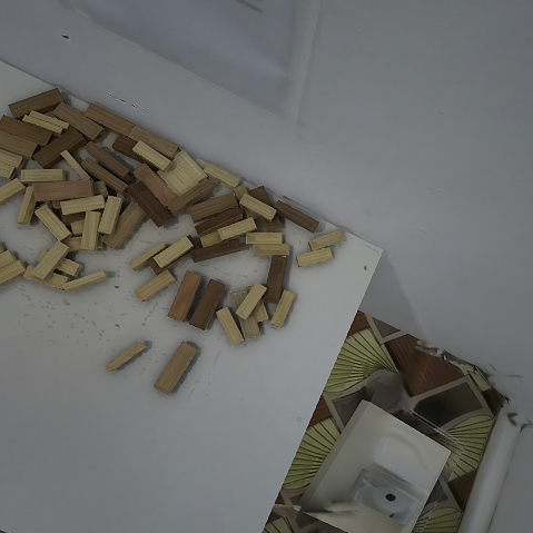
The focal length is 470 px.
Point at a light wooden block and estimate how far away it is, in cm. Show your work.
Position in the image: (170, 376)
Endpoints: (161, 390), (190, 345)
Span in pixels = √((190 - 161)² + (390 - 345)²) = 54 px
Real span ≈ 6.6 cm
Distance from the camera = focal length · real span / span in pixels = 470 · 6.6 / 54 = 57.4 cm
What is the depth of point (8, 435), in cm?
56.6
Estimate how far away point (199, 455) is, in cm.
60.1
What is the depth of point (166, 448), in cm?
59.6
